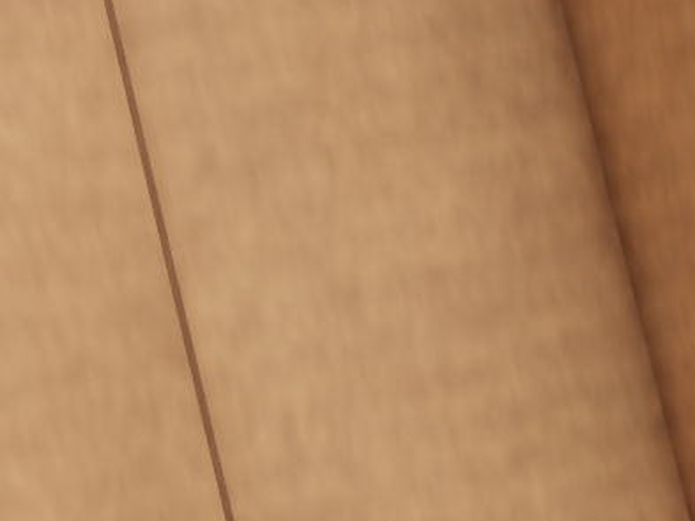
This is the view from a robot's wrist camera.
i need the depth for the spot at (453, 438)
Give it in cm. Format: JSON
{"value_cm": 13.3}

The spot at (485, 447): less than 30 cm from camera? Format: JSON
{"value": true}

Depth reading at the spot at (20, 193) (cm)? Format: JSON
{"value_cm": 12.0}

How far into the scene is the spot at (402, 474), counting from the camera (cm)? Format: JSON
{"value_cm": 13.1}

Find the distance between the spot at (595, 309) and the camera. Give it in cm. Format: JSON
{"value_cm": 14.0}

Tell me the distance from the viewpoint to the spot at (274, 60). Give it in cm. Format: JSON
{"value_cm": 13.5}

